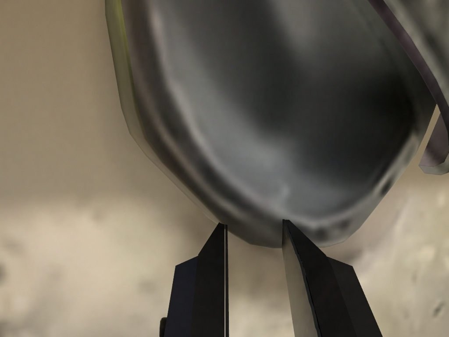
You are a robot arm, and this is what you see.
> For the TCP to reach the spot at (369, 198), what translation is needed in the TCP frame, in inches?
right 1.5 inches; up 0.2 inches; forward 0.4 inches
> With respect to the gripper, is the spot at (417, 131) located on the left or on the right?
right
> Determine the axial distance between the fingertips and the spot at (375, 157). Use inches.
0.5 inches
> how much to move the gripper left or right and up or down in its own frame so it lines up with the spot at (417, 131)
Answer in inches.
right 2.1 inches; up 0.9 inches
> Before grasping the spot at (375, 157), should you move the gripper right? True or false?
true
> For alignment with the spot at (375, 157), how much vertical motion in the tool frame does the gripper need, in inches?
up 0.7 inches
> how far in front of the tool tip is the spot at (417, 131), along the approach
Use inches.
0.9 inches
